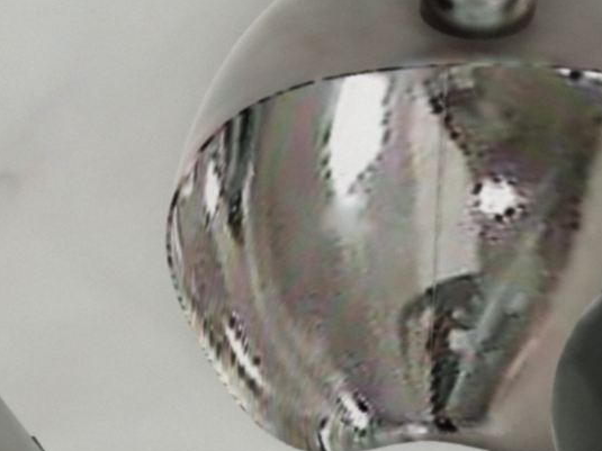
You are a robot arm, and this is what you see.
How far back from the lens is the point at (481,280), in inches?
11.8 in
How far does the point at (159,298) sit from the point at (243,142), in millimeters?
75 mm
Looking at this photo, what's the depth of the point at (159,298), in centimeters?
31.4 cm
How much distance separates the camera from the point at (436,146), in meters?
0.271 m
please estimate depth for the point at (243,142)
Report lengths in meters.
0.252 m
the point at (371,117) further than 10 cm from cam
Yes
